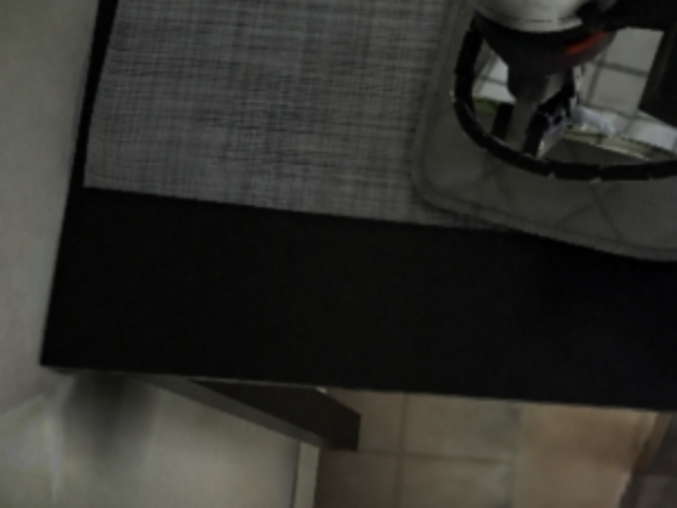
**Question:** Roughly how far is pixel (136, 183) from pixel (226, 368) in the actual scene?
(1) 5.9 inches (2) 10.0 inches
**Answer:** (1) 5.9 inches

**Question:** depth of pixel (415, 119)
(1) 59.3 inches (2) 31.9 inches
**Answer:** (2) 31.9 inches

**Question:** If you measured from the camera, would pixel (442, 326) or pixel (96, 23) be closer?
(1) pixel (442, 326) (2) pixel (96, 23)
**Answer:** (1) pixel (442, 326)

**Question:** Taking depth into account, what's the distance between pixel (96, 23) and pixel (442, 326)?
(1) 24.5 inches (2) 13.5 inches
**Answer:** (2) 13.5 inches

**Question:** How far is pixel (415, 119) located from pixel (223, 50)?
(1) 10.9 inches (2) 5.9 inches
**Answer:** (2) 5.9 inches

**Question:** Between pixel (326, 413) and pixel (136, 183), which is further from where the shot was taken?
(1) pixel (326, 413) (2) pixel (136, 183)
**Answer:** (1) pixel (326, 413)

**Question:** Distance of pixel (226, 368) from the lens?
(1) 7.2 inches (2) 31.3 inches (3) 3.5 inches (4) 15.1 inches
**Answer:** (2) 31.3 inches

